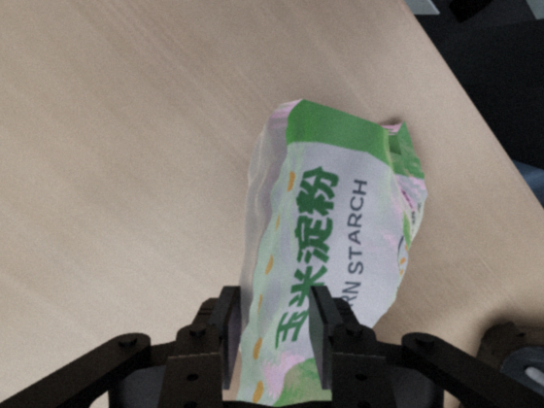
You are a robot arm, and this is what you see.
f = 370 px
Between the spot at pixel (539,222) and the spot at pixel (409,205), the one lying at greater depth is the spot at pixel (539,222).
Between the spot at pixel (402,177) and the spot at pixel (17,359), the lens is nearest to the spot at pixel (402,177).
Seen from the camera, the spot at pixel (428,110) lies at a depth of 265mm.
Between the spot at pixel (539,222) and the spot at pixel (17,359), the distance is 441mm.
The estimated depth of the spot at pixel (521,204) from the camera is 297mm.
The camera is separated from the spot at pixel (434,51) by 252mm.
